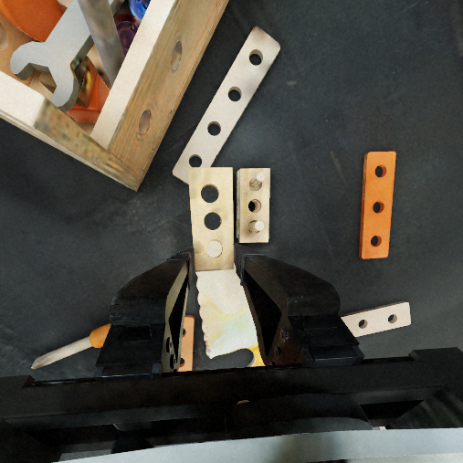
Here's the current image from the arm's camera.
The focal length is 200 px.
the orange flat strip seen at 371,226 physical width (centimetres): 3.2
est. length of the flat wooden strip seen at 203,142 (centimetres): 15.1
the flat wooden strip seen at 203,142 depth (centimetres): 19.2
the orange flat strip seen at 371,226 measured length (centimetres): 11.0
the flat wooden strip seen at 203,142 width across (centimetres): 3.0
the grey toy wrench seen at 74,45 distance from lens (centimetres): 13.3
